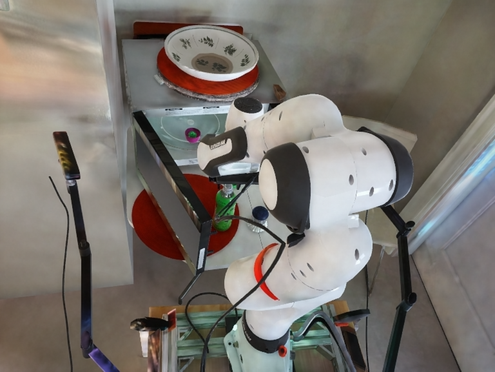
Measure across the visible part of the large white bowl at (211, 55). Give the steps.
Actual span ≈ 33.0 cm
Opposite edges: (166, 53), (258, 53)
Span in pixels = 258 - 166 = 92 px
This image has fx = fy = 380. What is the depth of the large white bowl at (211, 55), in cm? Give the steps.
Depth = focal length * actual span / span in pixels = 380 * 33.0 / 92 = 136.3 cm
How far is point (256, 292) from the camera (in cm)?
70.1
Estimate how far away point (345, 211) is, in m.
0.50
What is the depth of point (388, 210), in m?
1.17
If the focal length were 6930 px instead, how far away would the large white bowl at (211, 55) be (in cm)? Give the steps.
Depth = focal length * actual span / span in pixels = 6930 * 33.0 / 92 = 2485.8 cm
